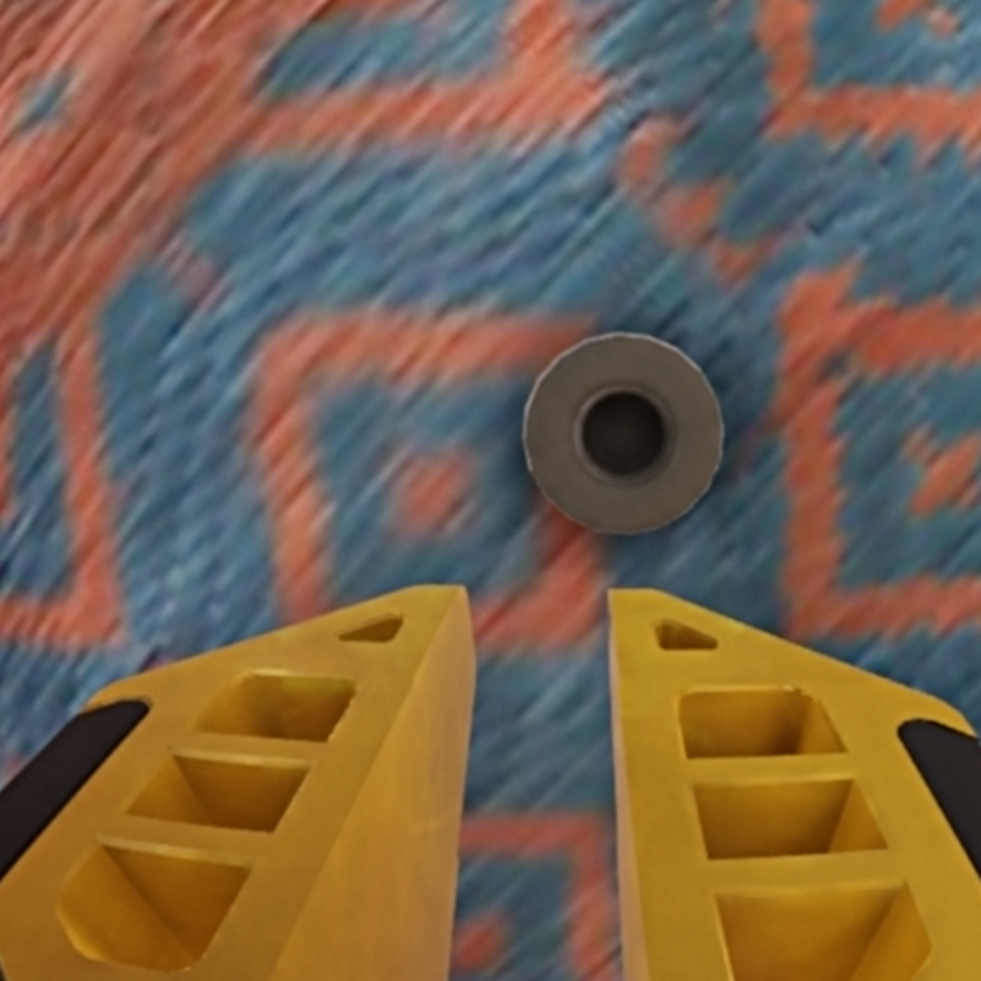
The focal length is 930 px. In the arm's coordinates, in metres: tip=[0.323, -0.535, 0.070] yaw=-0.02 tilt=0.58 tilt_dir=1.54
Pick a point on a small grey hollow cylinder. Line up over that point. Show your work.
Small grey hollow cylinder: pixel (631, 465)
Where the gripper would land: (551, 572)
Offset right in the picture ≈ 0.011 m
Offset up in the picture ≈ 0.014 m
Picture right, in the arm's axes = (cos(yaw), sin(yaw)) = (cos(-0.02), sin(-0.02)) = (1.000, -0.020)
Picture up, in the arm's axes = (-sin(yaw), cos(yaw)) = (0.020, 1.000)
Move = offset right · picture right + offset up · picture up = 0.011 · (1.000, -0.020) + 0.014 · (0.020, 1.000) = (0.011, 0.014) m
Goal = tip + move = (0.323, -0.535) + (0.011, 0.014) = (0.334, -0.521) m
Distance to move = √(0.011² + 0.014²) = 0.018 m
Already lined up (within 0.02 m)? 0.018 < 0.02, so yes
